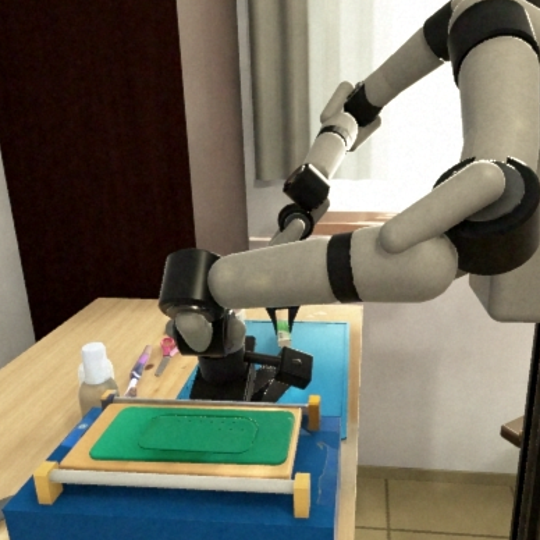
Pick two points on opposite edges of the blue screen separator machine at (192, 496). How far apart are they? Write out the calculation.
Physical size: about 27.6 cm
Opposite edges: (20, 488), (339, 504)
Apparent size = sqrt((339 - 20)^2 + (504 - 488)^2) = 319 px
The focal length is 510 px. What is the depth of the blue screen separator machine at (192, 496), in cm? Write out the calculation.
Depth = focal length * physical size / apparent size = 510 * 27.6 / 319 = 44.1 cm
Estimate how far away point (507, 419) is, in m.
1.680
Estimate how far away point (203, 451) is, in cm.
44.1
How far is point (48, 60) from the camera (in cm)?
102.2
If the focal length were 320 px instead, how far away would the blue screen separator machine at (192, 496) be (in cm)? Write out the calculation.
Depth = focal length * physical size / apparent size = 320 * 27.6 / 319 = 27.7 cm
